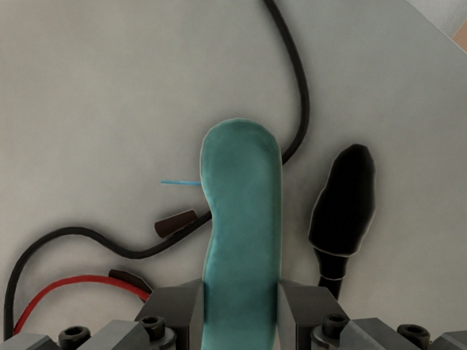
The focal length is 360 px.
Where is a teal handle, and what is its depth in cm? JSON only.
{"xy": [239, 156], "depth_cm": 10.7}
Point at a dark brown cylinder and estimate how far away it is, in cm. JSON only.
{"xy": [182, 218], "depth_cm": 14.1}
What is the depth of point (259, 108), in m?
0.140
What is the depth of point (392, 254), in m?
0.149
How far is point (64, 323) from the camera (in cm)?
15.4
